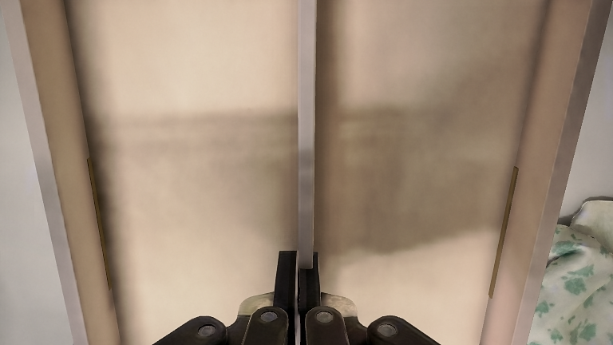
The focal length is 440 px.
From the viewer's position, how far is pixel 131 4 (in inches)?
6.06

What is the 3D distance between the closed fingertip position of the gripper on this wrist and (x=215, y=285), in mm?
41

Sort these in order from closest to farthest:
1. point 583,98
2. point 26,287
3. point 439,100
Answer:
point 583,98 < point 439,100 < point 26,287

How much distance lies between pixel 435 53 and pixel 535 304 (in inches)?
4.01

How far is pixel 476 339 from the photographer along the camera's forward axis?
20.7cm

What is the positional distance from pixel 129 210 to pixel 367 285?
4.19 inches

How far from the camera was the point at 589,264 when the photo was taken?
316 mm

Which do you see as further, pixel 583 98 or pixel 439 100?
pixel 439 100

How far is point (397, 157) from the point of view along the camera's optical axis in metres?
0.173

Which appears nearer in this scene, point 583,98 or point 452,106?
point 583,98

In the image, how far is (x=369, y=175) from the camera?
17.6 centimetres

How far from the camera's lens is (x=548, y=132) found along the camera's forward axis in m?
0.151

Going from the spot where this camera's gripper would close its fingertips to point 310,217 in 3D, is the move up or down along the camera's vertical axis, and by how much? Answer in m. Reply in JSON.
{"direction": "up", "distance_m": 0.025}

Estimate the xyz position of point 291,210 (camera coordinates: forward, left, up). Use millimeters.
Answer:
(183, 6, -16)

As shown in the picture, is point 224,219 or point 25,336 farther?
point 25,336

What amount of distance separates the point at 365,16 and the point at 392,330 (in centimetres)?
10.4

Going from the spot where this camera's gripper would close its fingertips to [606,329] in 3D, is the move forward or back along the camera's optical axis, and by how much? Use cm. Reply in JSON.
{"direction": "forward", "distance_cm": 15.7}

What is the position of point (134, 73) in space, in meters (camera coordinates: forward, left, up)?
(0.162, 0.063, 0.036)

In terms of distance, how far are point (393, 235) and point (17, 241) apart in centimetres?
31.9

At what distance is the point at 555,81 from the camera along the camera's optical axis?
0.481ft

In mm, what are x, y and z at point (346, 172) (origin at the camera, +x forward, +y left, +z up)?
(176, -16, 0)

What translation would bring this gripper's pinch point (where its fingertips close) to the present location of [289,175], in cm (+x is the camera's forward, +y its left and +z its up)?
(-0.5, 0.4, 3.9)

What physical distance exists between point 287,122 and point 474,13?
7.7 cm

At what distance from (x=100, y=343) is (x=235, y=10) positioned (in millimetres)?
147

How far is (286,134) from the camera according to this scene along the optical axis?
17.1cm

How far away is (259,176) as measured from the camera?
6.98 inches

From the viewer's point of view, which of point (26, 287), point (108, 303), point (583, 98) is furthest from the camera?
point (26, 287)
